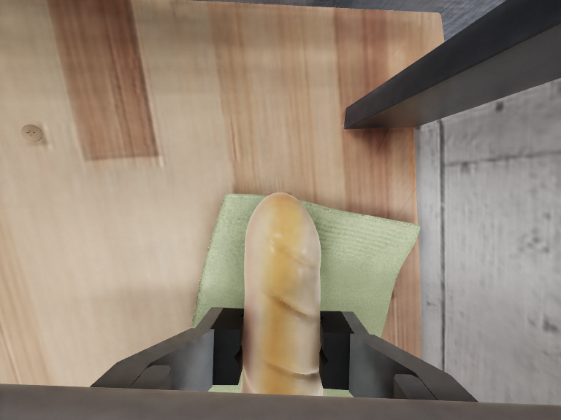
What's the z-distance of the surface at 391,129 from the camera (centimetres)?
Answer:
11.2 cm
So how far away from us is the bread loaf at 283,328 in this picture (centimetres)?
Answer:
6.1 cm
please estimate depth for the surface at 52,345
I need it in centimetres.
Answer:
9.0 cm
